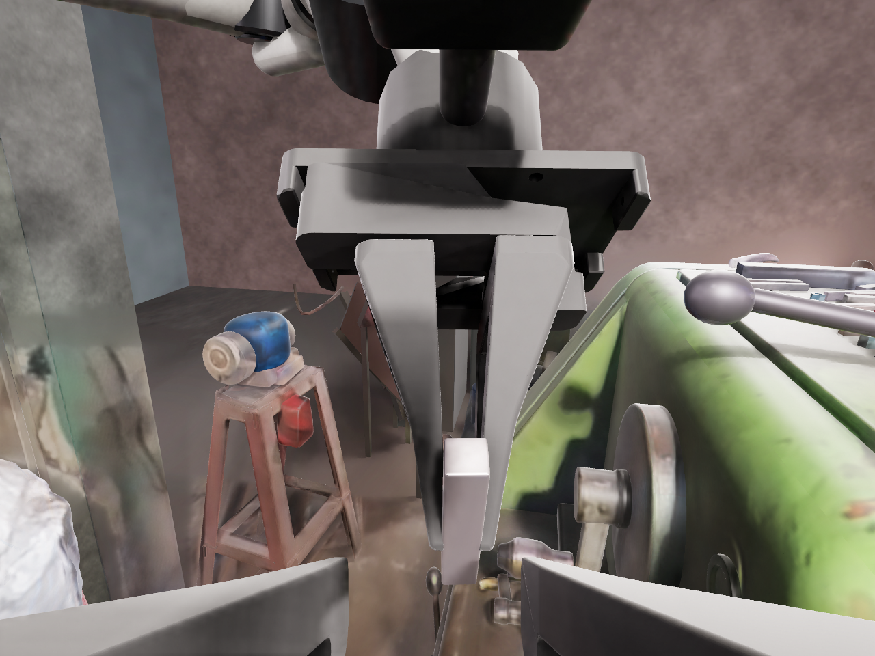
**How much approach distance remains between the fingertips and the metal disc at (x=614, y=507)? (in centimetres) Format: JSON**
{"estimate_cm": 34.3}

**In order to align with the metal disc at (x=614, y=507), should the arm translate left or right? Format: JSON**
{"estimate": "right"}

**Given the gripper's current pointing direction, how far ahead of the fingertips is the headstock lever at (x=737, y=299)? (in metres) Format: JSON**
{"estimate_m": 0.212}

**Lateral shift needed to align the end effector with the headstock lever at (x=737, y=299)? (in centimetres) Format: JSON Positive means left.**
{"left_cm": -17.6}

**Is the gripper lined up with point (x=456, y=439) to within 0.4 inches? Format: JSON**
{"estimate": false}

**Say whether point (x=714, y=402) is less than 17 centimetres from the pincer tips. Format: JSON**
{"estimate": false}

